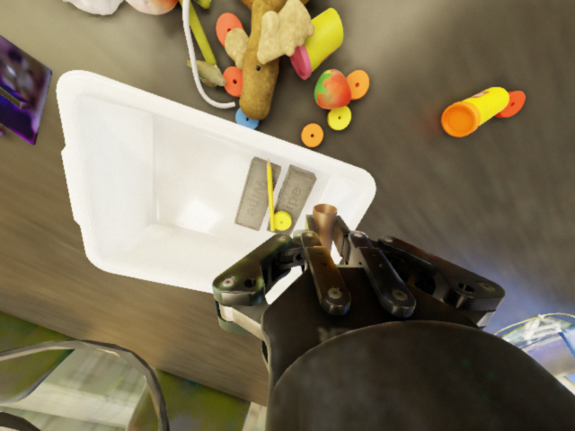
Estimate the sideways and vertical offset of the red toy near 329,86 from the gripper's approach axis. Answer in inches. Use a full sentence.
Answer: It's 0.7 inches right and 5.4 inches up in the gripper's frame.
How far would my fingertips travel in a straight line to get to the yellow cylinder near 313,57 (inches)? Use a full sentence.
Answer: Measured from the fingertips, the yellow cylinder near 313,57 is 8.0 inches away.
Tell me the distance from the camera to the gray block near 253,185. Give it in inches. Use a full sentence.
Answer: Relative to the camera, the gray block near 253,185 sits at a depth of 11.7 inches.
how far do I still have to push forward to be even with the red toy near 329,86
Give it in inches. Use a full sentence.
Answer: The red toy near 329,86 lies ahead of the gripper tips, along the gripper axis, by 4.5 inches.
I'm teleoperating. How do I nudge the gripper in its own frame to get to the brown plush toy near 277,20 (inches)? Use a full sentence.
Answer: The gripper-frame move from the fingertips to the brown plush toy near 277,20 is 1.7 inches left, 7.4 inches up and 3.5 inches forward.
